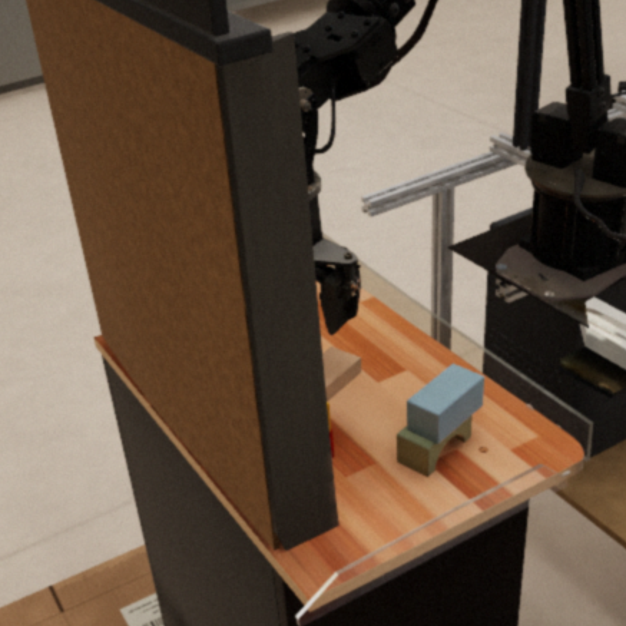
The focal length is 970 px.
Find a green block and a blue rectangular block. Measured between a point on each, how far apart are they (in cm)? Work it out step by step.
Green block: pixel (421, 463), depth ≈ 73.6 cm
Blue rectangular block: pixel (427, 407), depth ≈ 71.6 cm
Gap in the image plane ≈ 4.3 cm
Depth gap = 73.6 − 71.6 = 2.0 cm
Total distance = √(gap in the image plane² + depth gap²) = √(4.3² + 2.0²) = 4.7 cm
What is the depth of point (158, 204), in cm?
64.1
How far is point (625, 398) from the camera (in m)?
1.244
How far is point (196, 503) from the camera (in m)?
0.834
